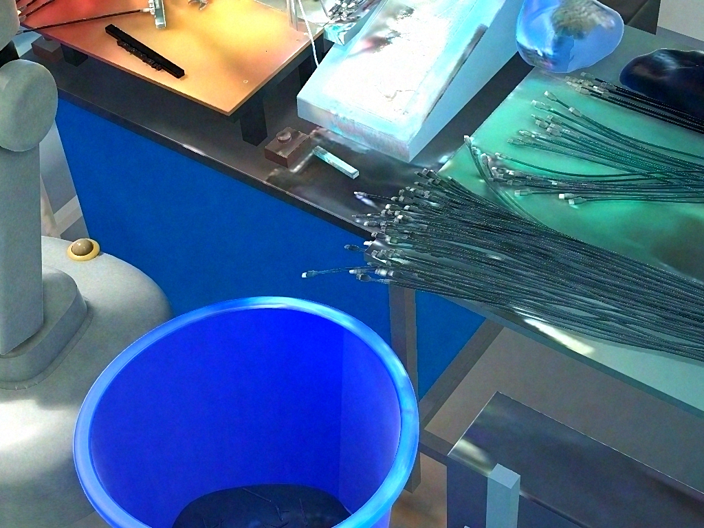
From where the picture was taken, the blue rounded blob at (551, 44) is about 2.13 m away.
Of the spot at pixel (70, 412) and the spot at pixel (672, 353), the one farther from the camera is the spot at pixel (70, 412).
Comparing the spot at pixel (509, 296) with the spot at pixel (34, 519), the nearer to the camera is the spot at pixel (509, 296).
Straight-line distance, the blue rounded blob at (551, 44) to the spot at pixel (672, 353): 0.63 m.
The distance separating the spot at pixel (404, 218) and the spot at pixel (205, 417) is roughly 0.57 m.
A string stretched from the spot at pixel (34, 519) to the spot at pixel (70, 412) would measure 0.21 m.
